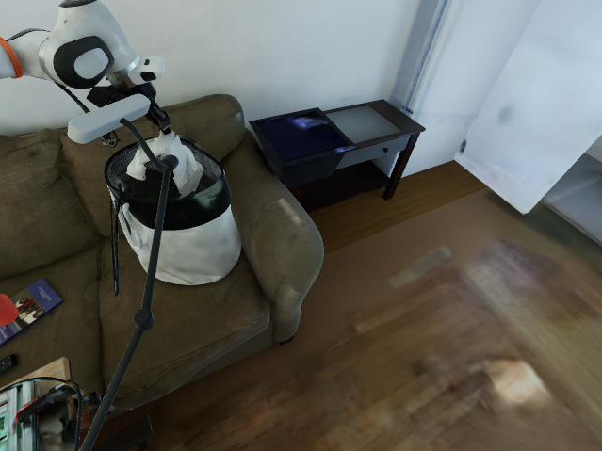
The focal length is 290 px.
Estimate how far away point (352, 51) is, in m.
1.70
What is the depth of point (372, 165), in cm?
223.3
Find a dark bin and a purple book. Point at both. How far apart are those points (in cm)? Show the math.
Dark bin: pixel (312, 170), depth ≈ 129.7 cm
Purple book: pixel (38, 296), depth ≈ 103.9 cm
Difference across the image ≈ 108.7 cm
Depth difference = 129.7 - 103.9 = 25.8 cm
Straight-line distance = sqrt(difference across the image^2 + depth difference^2) = sqrt(108.7^2 + 25.8^2) = 111.7 cm
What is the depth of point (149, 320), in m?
0.41
